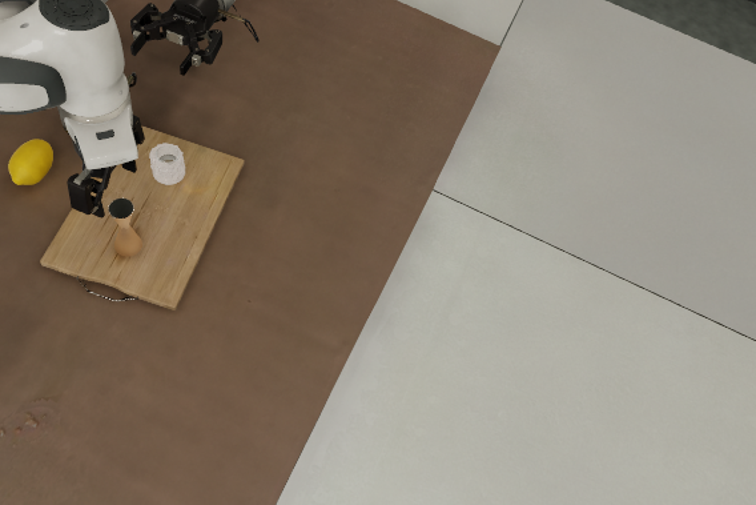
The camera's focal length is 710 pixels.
> Need the yellow lemon's length. Give it in inches.
3.5
> Can I get the width of the yellow lemon (inches)?
2.4
> Range to the metal jigger (inches)?
45.1
> Estimate the camera's range to the yellow lemon. Give it in inches.
48.1
